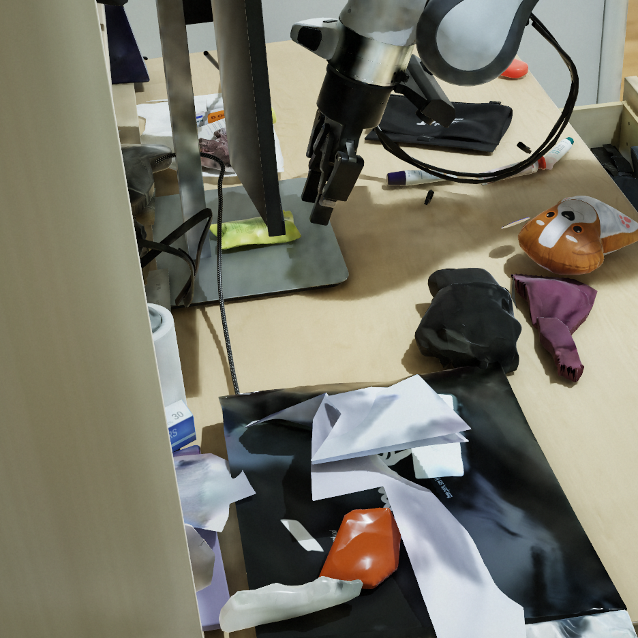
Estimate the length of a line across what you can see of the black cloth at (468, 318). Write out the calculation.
Actual size: about 9.4 cm
Opposite edges: (424, 314), (520, 323)
Size in the image = sqrt((520 - 424)^2 + (323 - 314)^2) = 96 px
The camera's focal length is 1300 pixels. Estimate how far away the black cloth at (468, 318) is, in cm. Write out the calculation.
Depth = focal length * actual size / size in the image = 1300 * 9.4 / 96 = 127.3 cm
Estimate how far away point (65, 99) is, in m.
0.724
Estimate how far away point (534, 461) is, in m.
1.143
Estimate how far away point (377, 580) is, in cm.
101.5
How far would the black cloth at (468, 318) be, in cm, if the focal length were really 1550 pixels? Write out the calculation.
Depth = focal length * actual size / size in the image = 1550 * 9.4 / 96 = 151.8 cm
